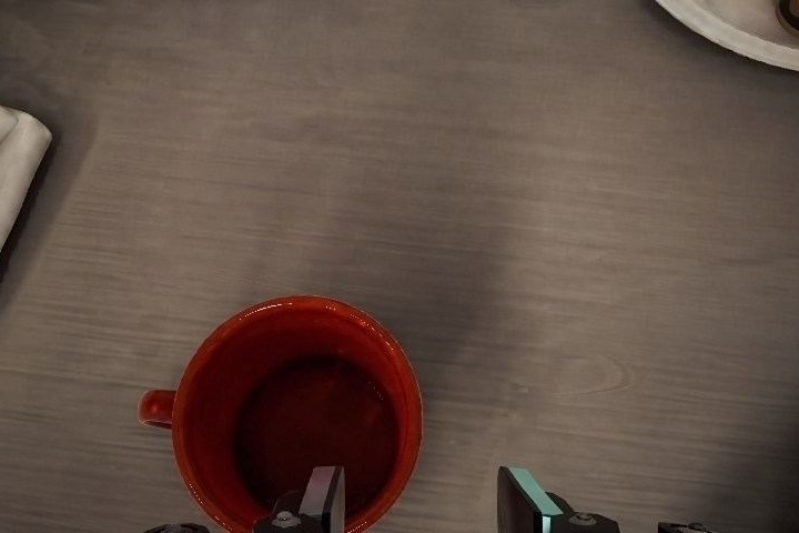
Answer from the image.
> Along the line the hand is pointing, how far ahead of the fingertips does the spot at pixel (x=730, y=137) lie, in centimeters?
Around 19.8 centimeters
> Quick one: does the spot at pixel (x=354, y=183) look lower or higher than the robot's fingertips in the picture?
Higher
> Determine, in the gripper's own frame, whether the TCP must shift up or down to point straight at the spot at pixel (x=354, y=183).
Up
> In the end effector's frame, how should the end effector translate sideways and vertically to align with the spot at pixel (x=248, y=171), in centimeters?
Left 8.5 centimeters, up 11.9 centimeters
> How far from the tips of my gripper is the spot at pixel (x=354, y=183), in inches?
Around 8.6 inches
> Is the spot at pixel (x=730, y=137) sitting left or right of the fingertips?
Right
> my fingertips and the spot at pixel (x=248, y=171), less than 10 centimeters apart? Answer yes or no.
No
